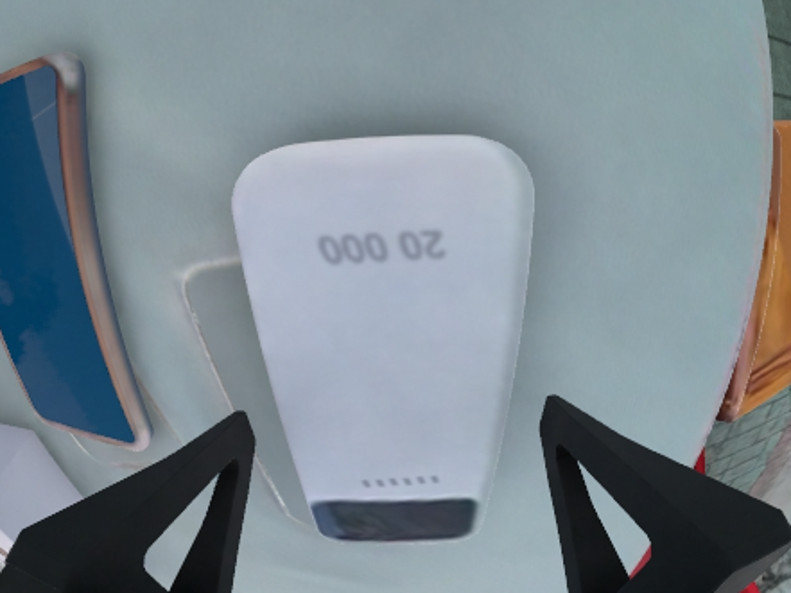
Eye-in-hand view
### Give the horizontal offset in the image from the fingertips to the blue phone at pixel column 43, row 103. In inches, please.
left by 4.4

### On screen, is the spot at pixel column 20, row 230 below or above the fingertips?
above

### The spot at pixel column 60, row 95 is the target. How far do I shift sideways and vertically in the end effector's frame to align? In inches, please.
left by 4.1 and up by 4.1

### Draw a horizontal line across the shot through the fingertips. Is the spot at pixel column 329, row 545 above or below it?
below

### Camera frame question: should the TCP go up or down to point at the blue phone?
up

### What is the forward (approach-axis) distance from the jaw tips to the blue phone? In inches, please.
0.7

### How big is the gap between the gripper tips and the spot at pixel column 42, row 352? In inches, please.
6.1

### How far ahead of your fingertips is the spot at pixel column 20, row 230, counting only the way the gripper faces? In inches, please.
0.7

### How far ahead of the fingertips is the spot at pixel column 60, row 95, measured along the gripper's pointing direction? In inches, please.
0.7

